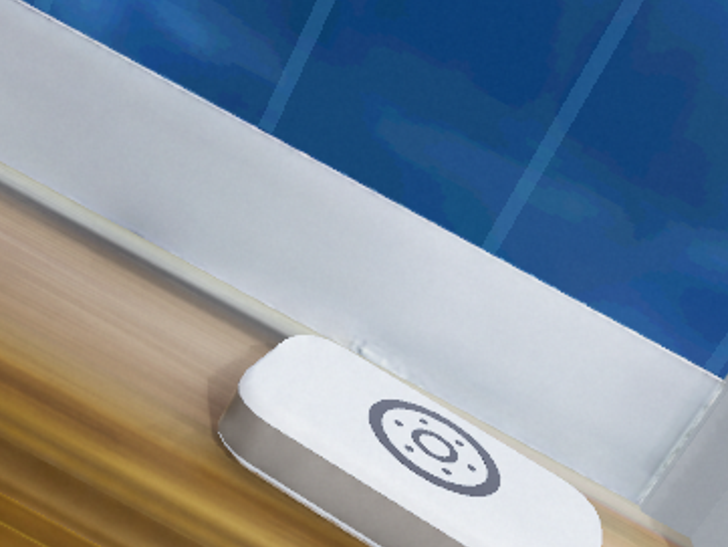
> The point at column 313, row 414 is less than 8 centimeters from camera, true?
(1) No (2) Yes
(1) No
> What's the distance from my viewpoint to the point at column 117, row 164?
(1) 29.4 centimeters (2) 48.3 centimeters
(1) 29.4 centimeters
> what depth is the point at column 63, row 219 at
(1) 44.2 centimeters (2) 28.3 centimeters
(2) 28.3 centimeters
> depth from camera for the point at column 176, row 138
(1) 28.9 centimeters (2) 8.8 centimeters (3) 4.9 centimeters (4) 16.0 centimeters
(1) 28.9 centimeters
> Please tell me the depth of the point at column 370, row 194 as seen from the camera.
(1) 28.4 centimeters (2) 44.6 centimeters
(1) 28.4 centimeters
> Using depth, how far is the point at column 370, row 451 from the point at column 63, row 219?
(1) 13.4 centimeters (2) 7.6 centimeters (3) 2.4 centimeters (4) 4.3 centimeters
(1) 13.4 centimeters
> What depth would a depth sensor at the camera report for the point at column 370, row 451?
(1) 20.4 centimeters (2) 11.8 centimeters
(1) 20.4 centimeters
